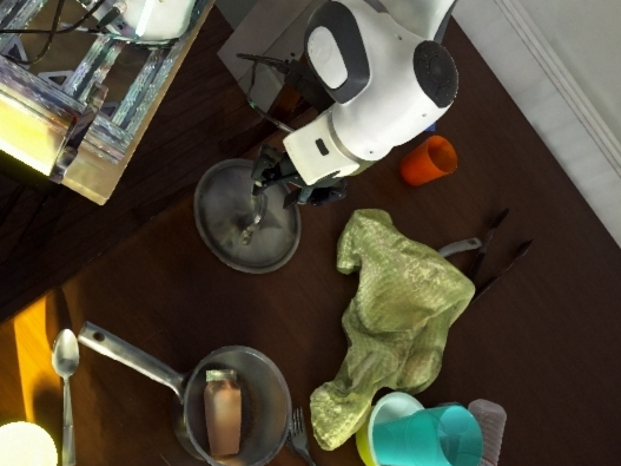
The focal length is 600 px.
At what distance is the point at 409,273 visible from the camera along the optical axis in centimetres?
103.4

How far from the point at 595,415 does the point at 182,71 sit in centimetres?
146.7

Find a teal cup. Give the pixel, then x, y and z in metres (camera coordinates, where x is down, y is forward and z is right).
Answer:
(455, 435), at (0.292, 0.901, 0.208)

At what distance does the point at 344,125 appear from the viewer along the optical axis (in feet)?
2.283

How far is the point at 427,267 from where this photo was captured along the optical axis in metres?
1.041

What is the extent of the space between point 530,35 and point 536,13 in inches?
1.88

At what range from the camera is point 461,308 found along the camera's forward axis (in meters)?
1.086

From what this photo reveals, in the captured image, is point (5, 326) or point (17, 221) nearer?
point (5, 326)

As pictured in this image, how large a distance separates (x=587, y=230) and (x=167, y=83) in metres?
1.060

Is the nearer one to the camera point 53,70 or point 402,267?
point 53,70

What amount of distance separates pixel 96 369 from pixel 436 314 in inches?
21.97

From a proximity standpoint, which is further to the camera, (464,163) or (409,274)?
(464,163)

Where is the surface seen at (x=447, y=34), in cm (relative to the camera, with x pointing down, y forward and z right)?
(-46.1, 143.1, 31.7)

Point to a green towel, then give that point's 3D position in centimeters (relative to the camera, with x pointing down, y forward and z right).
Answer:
(411,317), at (14.1, 103.0, 16.8)

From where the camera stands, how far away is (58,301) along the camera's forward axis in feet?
2.488

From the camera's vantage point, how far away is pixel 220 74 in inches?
78.53

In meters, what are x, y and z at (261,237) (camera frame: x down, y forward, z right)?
(0.007, 0.955, -0.079)

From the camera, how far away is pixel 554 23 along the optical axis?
136.4cm

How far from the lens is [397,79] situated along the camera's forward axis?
626mm

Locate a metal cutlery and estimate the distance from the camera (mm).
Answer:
[301, 440], 886 mm

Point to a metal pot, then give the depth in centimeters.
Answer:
(268, 382), 83.4 centimeters
